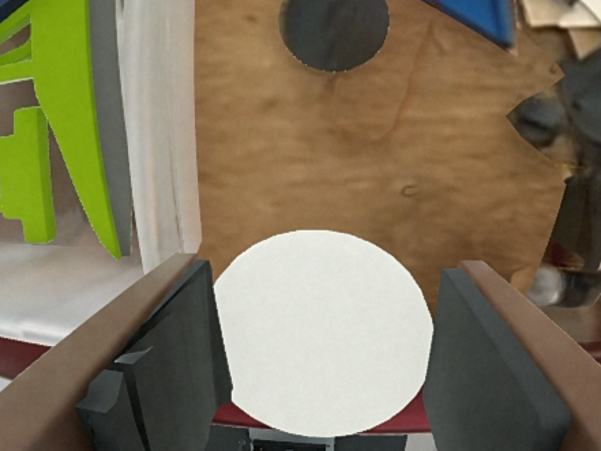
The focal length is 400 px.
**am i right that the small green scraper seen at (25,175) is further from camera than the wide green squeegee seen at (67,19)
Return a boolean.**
true

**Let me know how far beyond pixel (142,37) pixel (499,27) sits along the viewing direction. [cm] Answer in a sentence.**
Pixel (499,27) is 4.0 cm farther back.

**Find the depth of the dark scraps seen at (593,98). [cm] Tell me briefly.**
About 11.1 cm from the camera.

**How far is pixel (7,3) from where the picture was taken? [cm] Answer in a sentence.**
I'd estimate 10.6 cm.

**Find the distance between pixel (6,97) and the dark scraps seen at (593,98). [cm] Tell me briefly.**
About 22.8 cm, straight-line.

